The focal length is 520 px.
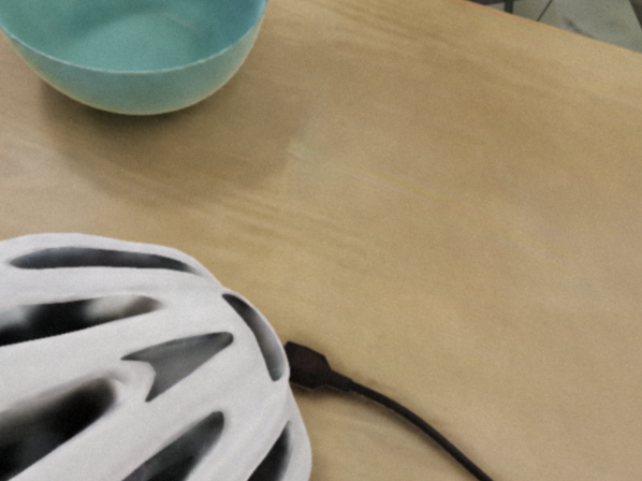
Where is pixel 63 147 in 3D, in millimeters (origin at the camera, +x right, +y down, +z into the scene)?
(-166, -60, 333)

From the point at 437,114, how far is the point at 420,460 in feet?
0.826

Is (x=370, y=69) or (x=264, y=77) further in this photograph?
(x=370, y=69)

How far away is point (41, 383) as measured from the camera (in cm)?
15.3

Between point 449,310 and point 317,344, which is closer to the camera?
point 317,344

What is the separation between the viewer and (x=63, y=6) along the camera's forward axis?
1.213ft

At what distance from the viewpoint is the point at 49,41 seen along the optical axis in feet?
1.168

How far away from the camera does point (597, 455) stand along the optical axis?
1.000ft

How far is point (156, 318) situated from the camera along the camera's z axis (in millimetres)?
179

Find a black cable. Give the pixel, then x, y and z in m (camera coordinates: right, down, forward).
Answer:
(311, 373), at (-0.005, 0.072, 0.283)

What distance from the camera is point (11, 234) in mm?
299

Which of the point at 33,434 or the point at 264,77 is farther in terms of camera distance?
the point at 264,77

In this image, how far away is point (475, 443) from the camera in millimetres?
294

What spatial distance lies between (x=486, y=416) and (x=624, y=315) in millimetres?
128

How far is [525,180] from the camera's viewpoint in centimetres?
39.3

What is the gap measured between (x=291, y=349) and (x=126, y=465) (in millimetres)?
143

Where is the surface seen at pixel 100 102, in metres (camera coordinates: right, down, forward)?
(-0.133, -0.083, 0.311)

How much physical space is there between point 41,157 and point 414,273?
0.818ft
